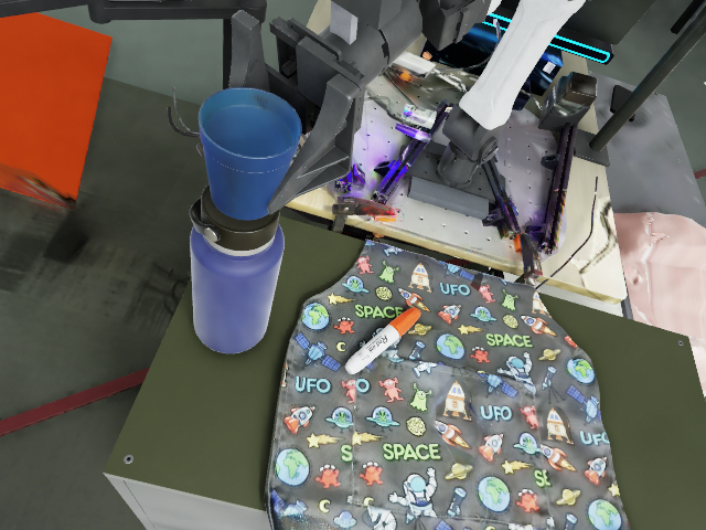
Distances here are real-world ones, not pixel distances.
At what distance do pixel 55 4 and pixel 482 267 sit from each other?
1.485 metres

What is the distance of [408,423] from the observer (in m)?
0.612

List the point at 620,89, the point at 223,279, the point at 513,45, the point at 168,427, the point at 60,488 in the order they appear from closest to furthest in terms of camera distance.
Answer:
the point at 223,279 → the point at 168,427 → the point at 513,45 → the point at 60,488 → the point at 620,89

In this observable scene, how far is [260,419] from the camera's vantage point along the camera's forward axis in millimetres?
576

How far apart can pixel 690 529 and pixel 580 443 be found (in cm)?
16.0

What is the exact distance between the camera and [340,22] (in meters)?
0.379

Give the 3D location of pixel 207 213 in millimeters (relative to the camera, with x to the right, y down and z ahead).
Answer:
(-124, -44, 427)

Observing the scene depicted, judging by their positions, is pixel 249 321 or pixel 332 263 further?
pixel 332 263

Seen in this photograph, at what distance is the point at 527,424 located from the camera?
0.645m

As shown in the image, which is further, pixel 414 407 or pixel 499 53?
pixel 499 53

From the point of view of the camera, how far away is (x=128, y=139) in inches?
69.15

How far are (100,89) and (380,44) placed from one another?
1.805 meters

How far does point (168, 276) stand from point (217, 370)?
3.236 feet

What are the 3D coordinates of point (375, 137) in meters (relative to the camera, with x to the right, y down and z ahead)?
(0.042, -0.234, 0.918)

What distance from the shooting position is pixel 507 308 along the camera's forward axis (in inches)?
29.45

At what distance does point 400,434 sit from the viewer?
60.3 centimetres

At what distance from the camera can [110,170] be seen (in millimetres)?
1664

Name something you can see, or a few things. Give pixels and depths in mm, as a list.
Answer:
- water bottle (239,301): 502 mm
- blue cup (260,159): 351 mm
